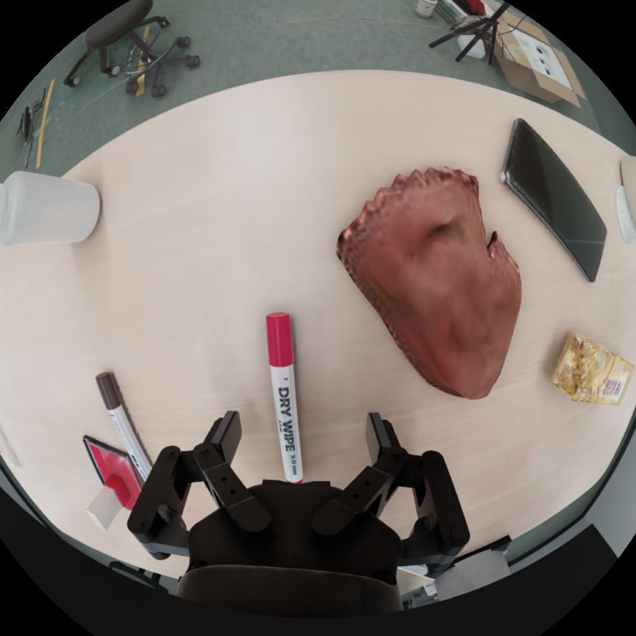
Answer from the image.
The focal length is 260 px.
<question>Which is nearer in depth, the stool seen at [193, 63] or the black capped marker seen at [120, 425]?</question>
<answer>The black capped marker</answer>
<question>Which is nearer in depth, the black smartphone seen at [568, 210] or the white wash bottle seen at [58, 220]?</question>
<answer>The white wash bottle</answer>
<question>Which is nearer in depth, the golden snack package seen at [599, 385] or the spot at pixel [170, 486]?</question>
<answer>The spot at pixel [170, 486]</answer>
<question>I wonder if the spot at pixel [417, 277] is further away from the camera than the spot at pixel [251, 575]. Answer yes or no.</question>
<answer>Yes</answer>
